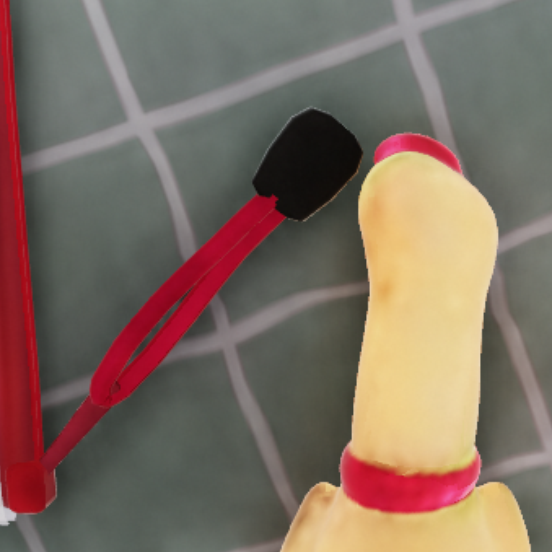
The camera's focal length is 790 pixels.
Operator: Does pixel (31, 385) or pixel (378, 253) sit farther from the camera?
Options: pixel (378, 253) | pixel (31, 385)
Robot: pixel (31, 385)
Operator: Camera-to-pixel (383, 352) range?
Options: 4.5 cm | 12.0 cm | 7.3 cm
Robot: 12.0 cm
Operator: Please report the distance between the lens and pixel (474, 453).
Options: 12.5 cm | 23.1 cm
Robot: 12.5 cm
